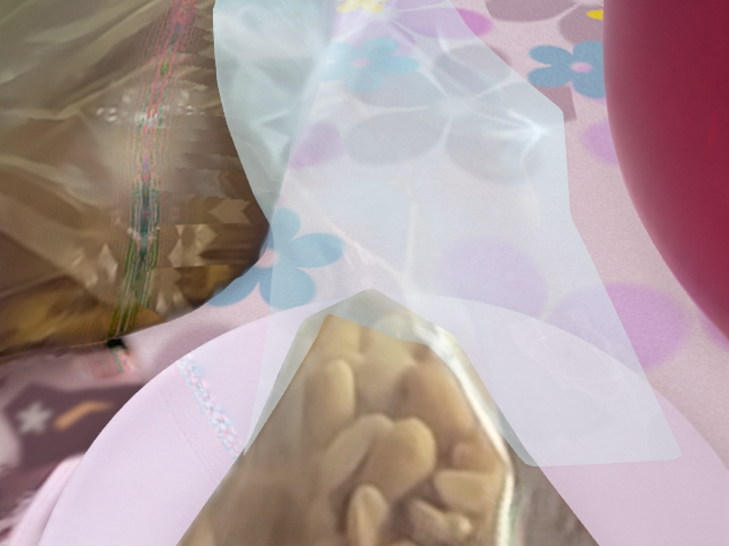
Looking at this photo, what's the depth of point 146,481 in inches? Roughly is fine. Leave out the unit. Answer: 6
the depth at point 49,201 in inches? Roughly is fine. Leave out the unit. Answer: 8
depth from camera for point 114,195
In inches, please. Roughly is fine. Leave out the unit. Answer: 8
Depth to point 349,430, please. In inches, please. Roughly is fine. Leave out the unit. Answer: 4
